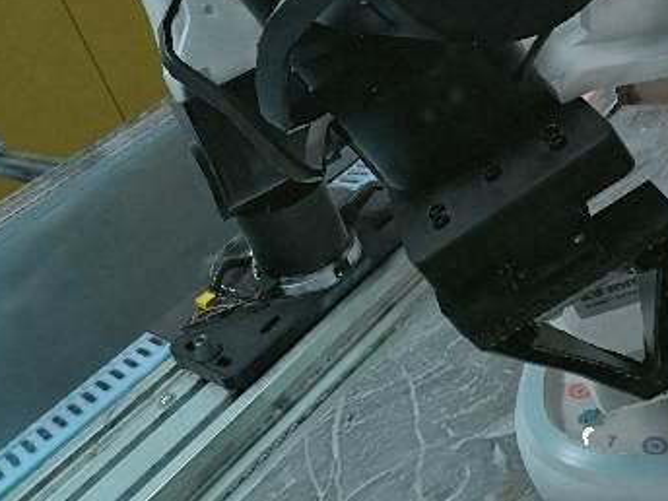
In this image, is point (239, 152) over 240 millimetres away from the camera?
Answer: Yes
Depth of point (317, 123) minus depth of point (484, 226)? Measure in mm. Write numbers in words.
Answer: Thirty-three millimetres
How far is point (274, 500) away from point (317, 123)? Measure in mm. Write numbers in words.
Answer: One hundred ninety-eight millimetres
Depth estimate for point (274, 500), please. Measure in mm. Write numbers in words.
Answer: Three hundred sixty-eight millimetres
In this picture, how far from the camera is point (344, 268)? Measure in mm. Write numbers in words.
Answer: Four hundred eighty-one millimetres
